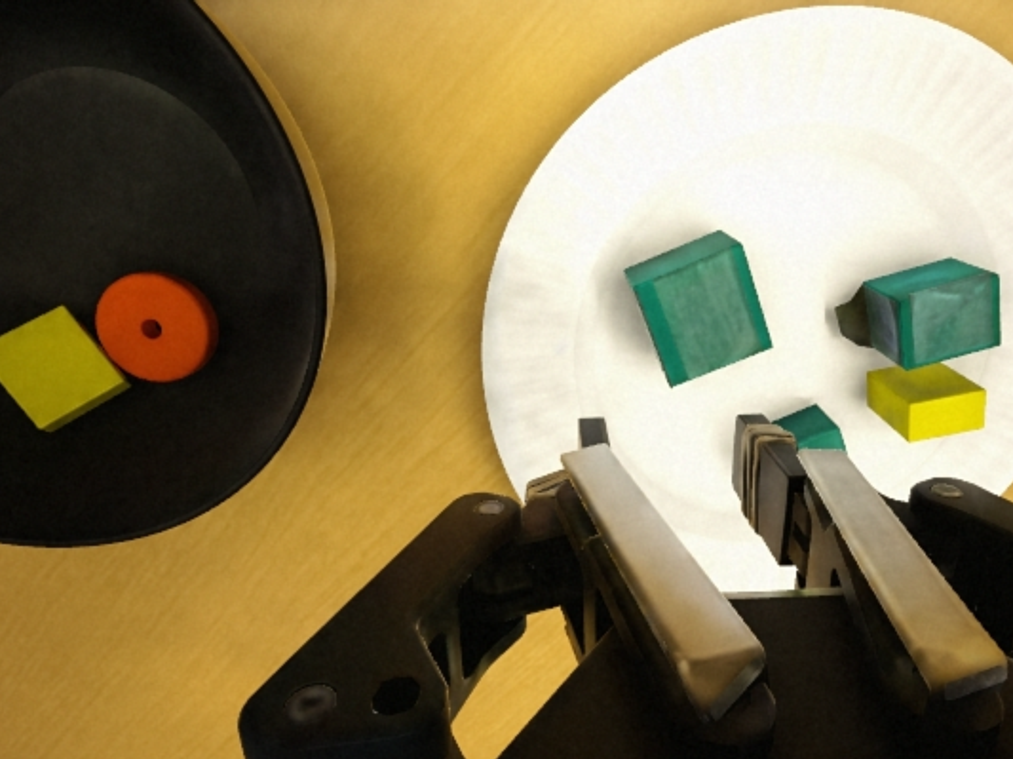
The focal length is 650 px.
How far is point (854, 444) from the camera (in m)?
0.269
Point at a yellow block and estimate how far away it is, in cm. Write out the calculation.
Position in the image: (69, 369)
Opposite edges: (19, 325), (87, 410)
Span in pixels = √((87 − 19)² + (410 − 325)²) = 109 px
Physical span ≈ 3.4 cm
Distance = focal length × physical span / span in pixels = 650 × 3.4 / 109 = 20.3 cm
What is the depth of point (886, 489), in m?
0.275
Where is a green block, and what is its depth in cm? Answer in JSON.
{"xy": [937, 297], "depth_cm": 21.6}
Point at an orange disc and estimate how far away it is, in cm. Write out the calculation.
Position in the image: (133, 337)
Opposite edges: (118, 364), (195, 287)
Span in pixels = √((195 − 118)² + (364 − 287)²) = 109 px
Physical span ≈ 3.8 cm
Distance = focal length × physical span / span in pixels = 650 × 3.8 / 109 = 22.7 cm
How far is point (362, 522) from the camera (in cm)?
27.2
